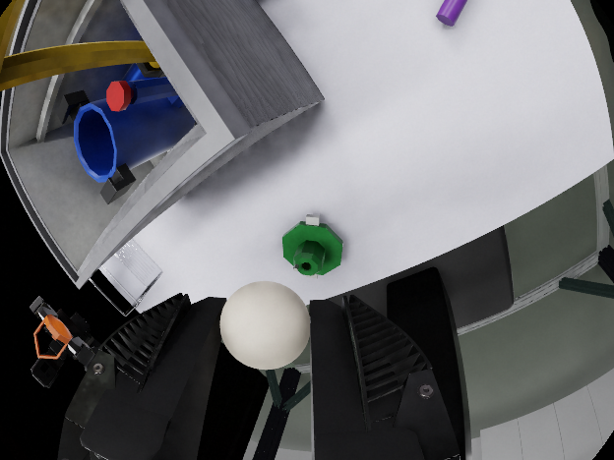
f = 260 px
Which one is more in the foreground, the table tennis ball at [257, 340] or the green flanged fitting at [318, 255]? Answer: The table tennis ball
how far is the surface at [28, 202] from the table tennis ball at [257, 340] in real life
Answer in mm. Answer: About 215 mm
Quick one: the surface at [48, 164] or the surface at [98, 61], which is farther out from the camera? Answer: The surface at [48, 164]
At what distance from the camera does the surface at [98, 208] appear in mm? Answer: About 173 mm
Quick sanity check: the surface at [306, 318] more than 160 mm out from the camera? Answer: No
The surface at [402, 337] vs the surface at [28, 202]: is the first one nearer the camera? Answer: Yes
260 mm — is the surface at [137, 36] closer than that to the camera? Answer: Yes
